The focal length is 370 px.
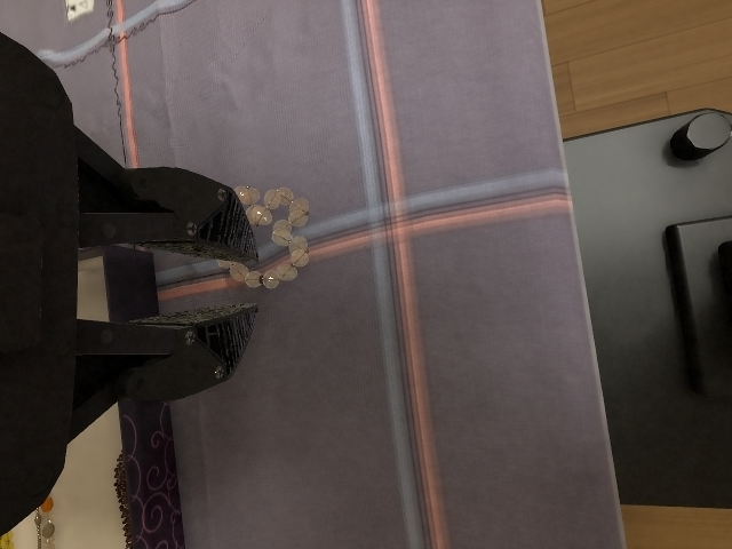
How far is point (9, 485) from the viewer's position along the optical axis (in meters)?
0.059

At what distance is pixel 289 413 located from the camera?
0.212 m

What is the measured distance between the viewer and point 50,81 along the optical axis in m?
0.066

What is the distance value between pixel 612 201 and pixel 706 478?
0.424 meters

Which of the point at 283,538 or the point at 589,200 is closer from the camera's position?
the point at 283,538

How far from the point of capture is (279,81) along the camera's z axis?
0.217 metres

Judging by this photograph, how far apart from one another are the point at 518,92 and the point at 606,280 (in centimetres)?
51.1

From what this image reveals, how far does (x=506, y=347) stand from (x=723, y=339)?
54.1cm

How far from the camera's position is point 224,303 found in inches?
8.90

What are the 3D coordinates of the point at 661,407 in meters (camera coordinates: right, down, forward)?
(0.441, 0.199, 0.556)

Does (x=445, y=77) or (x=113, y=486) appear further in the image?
(x=113, y=486)

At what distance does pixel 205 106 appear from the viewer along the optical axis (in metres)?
0.233

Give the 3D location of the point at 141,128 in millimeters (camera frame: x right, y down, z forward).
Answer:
(-150, -97, 248)

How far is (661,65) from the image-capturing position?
805mm

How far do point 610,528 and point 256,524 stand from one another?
0.182 meters

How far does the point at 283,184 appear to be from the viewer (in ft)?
0.707

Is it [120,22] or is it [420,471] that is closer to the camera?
[420,471]
